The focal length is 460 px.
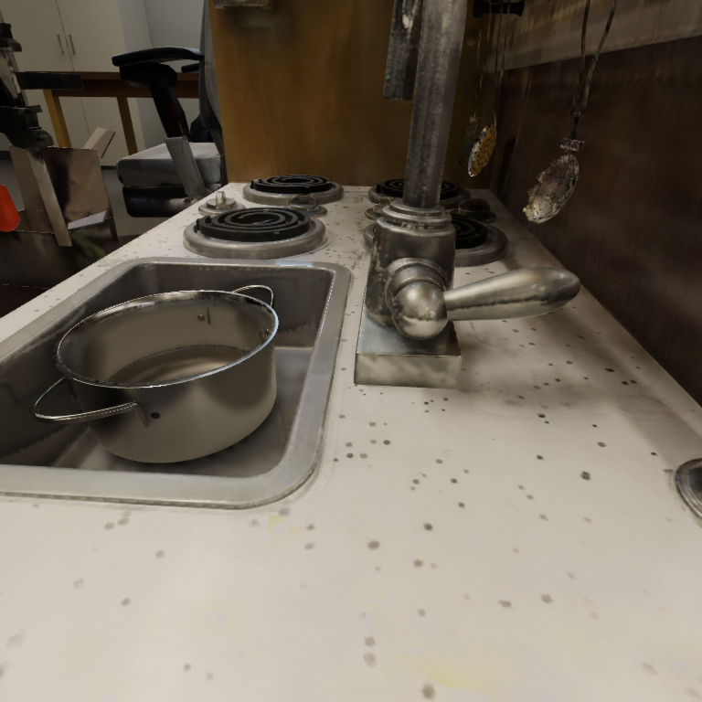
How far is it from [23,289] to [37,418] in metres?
1.132

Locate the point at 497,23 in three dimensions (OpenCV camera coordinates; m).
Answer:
(0.177, -0.395, 0.556)

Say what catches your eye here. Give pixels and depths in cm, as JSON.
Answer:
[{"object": "tap lever", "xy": [409, 298], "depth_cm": 19.3}, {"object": "hanging utensil", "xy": [546, 204], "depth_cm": 27.0}, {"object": "silver pot", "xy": [161, 346], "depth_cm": 34.5}, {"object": "tap spout", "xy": [428, 26], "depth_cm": 18.5}]

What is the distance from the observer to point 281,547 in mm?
145

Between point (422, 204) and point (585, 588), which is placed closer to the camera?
point (585, 588)

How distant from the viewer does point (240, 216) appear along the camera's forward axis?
441 millimetres

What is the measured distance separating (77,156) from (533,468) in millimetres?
1308

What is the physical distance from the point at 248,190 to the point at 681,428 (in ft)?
1.728

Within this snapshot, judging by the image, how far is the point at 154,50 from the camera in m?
1.028

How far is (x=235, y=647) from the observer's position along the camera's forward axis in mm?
119

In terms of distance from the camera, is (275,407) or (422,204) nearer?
(422,204)

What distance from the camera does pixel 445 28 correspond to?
18.3 centimetres

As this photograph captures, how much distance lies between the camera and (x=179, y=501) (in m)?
0.158

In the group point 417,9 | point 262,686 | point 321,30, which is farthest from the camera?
point 321,30

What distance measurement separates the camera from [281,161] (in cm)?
67.1

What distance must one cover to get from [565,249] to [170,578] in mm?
368

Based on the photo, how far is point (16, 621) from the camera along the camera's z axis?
0.408ft

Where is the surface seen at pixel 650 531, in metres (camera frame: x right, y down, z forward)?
(0.099, 0.059, 0.152)
